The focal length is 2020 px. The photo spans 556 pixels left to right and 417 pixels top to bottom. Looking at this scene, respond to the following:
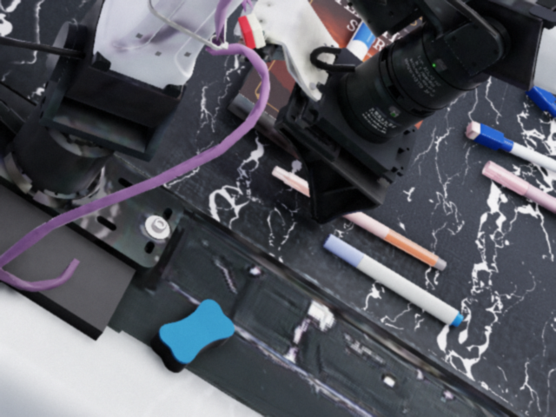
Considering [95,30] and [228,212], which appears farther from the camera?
[228,212]

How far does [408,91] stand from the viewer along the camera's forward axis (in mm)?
1404

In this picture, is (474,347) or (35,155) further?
(474,347)

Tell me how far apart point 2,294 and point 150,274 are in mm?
119

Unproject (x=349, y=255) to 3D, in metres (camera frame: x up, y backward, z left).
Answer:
(-0.036, -1.533, -0.054)

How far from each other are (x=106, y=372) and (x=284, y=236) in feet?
0.675

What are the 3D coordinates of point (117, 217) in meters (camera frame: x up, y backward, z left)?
(-0.006, -1.431, 0.113)

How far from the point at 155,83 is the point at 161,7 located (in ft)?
0.283

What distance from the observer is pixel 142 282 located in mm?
1438

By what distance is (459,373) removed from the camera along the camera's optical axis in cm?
153.4

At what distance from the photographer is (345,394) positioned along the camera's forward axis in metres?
1.475

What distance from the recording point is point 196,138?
153.3cm

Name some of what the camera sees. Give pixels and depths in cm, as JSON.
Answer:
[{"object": "blue marker cap", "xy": [492, 142], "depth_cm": 167.0}, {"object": "white marker", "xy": [549, 162], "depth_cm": 168.9}, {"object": "pink cap", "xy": [493, 174], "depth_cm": 165.0}, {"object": "orange pen", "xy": [415, 251], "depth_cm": 156.8}, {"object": "white pen", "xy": [430, 307], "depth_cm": 154.5}, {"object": "eraser", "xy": [179, 342], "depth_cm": 140.6}]

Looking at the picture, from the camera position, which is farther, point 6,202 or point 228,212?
point 228,212

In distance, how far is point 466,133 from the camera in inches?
65.70

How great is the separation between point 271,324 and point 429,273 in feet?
0.524

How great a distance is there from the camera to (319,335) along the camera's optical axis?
1493 mm

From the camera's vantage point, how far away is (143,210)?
56.87 inches
